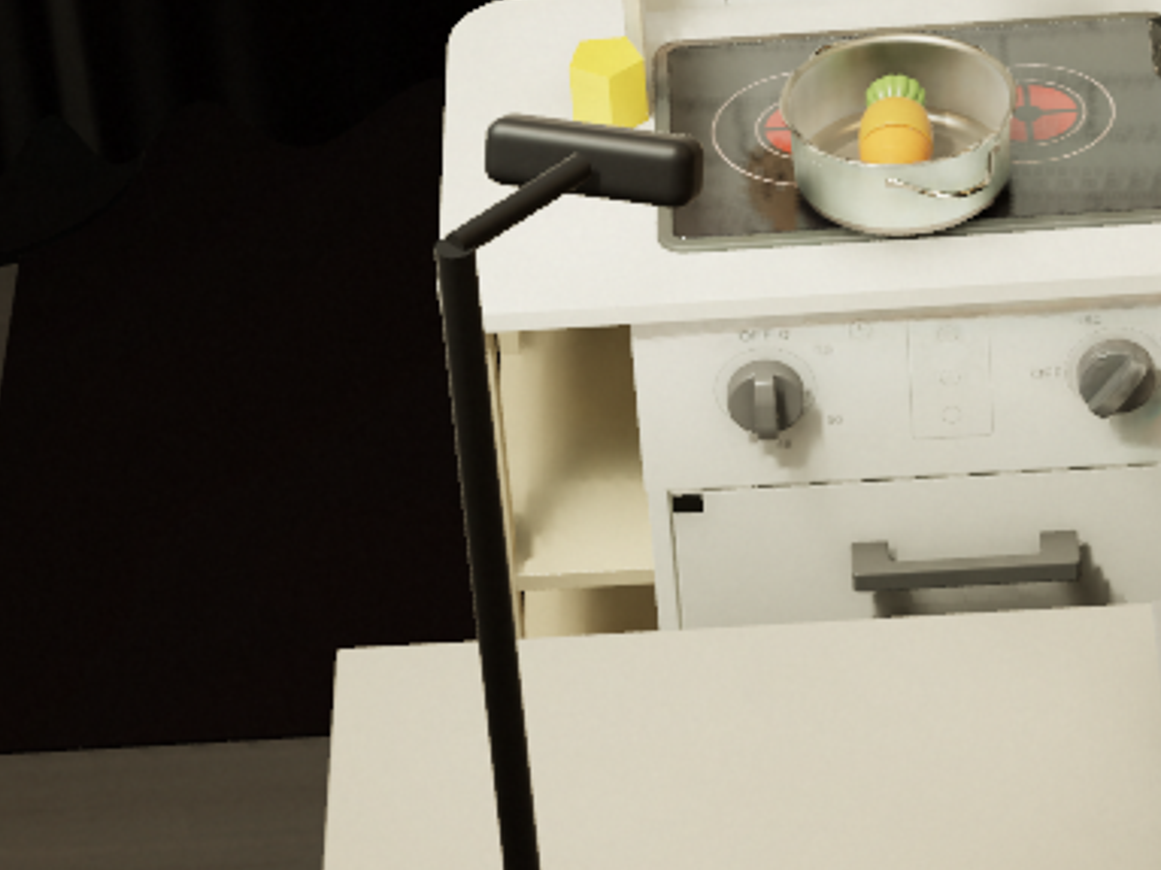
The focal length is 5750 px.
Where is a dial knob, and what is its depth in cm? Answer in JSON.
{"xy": [1101, 383], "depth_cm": 293.7}
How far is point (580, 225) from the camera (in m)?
2.975
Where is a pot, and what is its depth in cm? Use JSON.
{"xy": [974, 113], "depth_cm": 300.4}
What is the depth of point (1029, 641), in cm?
286.3
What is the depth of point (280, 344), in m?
3.838
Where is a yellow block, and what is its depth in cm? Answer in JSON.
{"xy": [613, 83], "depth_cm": 302.0}
